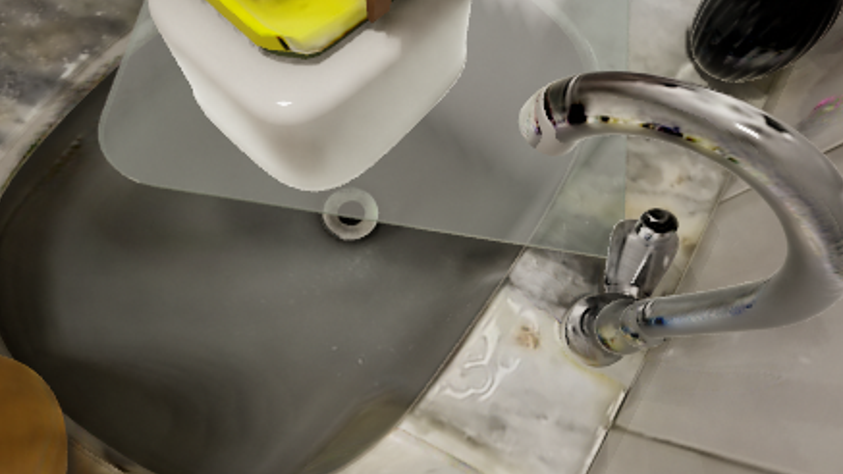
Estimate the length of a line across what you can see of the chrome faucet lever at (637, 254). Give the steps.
Real span ≈ 4.1 cm
Edge pixels: (608, 250), (672, 259)
Span in the image = √((672 − 608)² + (259 − 250)²) = 65 px
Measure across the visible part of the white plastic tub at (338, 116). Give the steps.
Real span ≈ 17.5 cm
Edge pixels: (187, 79), (466, 55)
Span in the image = √((466 − 187)² + (79 − 55)²) = 280 px
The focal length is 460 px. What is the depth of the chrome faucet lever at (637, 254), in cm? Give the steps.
Depth = focal length × real span ÷ span in the image = 460 × 4.1 ÷ 65 = 29.0 cm
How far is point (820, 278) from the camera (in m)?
0.145
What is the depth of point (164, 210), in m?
0.407
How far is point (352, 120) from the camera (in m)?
0.268
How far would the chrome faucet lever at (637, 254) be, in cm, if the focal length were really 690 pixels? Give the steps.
Depth = focal length × real span ÷ span in the image = 690 × 4.1 ÷ 65 = 43.5 cm
